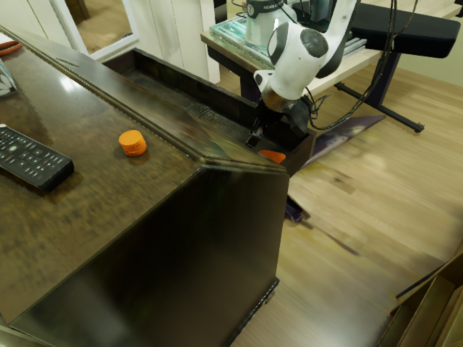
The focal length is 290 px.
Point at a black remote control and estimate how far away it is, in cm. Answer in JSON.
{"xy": [47, 172], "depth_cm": 38.1}
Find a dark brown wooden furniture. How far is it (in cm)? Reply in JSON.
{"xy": [154, 115], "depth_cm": 54.5}
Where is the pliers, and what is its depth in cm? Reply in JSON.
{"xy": [10, 50], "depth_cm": 65.5}
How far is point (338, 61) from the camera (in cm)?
70.6
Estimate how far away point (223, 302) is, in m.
0.776
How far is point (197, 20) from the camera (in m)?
1.991
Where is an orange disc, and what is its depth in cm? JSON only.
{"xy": [129, 139], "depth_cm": 41.4}
